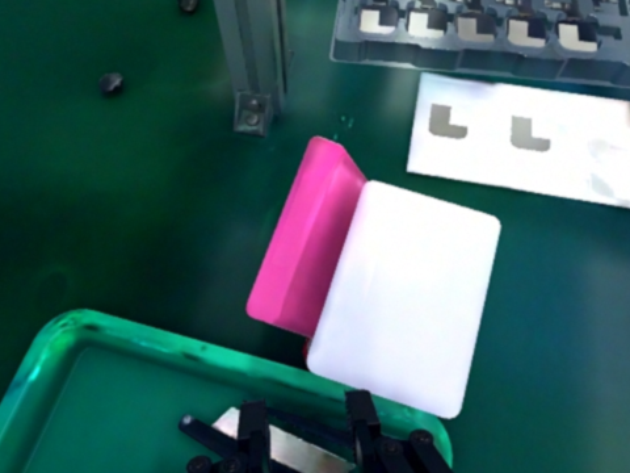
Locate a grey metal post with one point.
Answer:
(267, 66)

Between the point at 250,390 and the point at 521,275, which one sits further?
the point at 521,275

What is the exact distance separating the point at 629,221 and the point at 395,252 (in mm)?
265

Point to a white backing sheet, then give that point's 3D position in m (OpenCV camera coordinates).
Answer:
(601,142), at (0.245, -0.080, 0.419)

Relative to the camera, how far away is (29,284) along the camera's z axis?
36.3 centimetres

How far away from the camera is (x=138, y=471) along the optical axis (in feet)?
1.00

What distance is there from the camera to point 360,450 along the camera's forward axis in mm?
143

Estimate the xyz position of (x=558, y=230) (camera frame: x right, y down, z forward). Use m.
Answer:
(0.192, -0.004, 0.385)

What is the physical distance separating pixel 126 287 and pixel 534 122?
0.37 m

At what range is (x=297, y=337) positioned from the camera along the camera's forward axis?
34.6cm

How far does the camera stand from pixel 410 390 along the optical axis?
20.2 centimetres

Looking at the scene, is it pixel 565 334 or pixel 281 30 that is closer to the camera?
pixel 565 334

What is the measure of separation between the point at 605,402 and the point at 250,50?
36.4cm

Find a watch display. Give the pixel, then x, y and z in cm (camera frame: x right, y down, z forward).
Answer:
[578, 32], at (24.6, -19.1, 46.2)

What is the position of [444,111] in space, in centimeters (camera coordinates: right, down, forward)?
(11.4, -11.1, 43.3)

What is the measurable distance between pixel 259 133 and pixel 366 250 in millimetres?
227

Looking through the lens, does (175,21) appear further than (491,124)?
Yes

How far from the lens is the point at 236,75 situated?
1.321 feet

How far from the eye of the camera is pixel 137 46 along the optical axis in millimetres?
475

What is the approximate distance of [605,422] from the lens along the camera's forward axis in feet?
1.05
